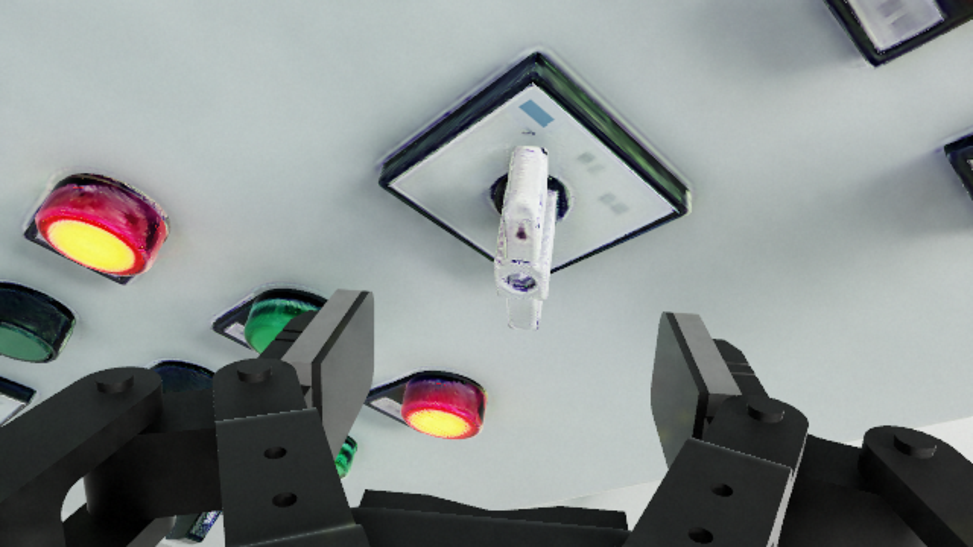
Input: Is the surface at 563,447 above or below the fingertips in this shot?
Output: below
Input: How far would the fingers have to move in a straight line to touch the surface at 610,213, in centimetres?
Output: 4
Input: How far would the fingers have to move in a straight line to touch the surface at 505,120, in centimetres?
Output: 5
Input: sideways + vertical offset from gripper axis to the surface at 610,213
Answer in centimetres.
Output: 2 to the right and 2 up
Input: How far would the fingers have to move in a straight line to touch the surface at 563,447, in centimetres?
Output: 16
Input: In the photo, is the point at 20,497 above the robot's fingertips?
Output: no
